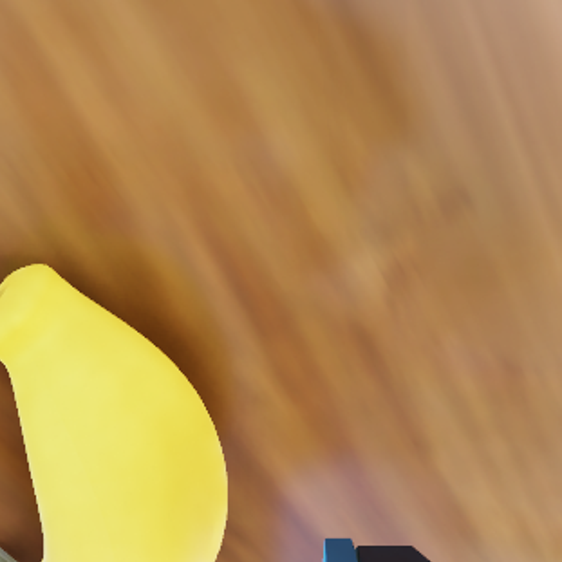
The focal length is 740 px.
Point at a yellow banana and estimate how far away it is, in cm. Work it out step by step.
Position in the image: (147, 515)
Opposite edges: (29, 461), (222, 450)
Apparent size = sqrt((222 - 29)^2 + (461 - 450)^2) = 193 px
Real size ≈ 2.8 cm
Distance = focal length * real size / apparent size = 740 * 2.8 / 193 = 10.7 cm
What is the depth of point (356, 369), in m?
0.116
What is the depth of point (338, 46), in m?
0.086
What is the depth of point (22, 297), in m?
0.098
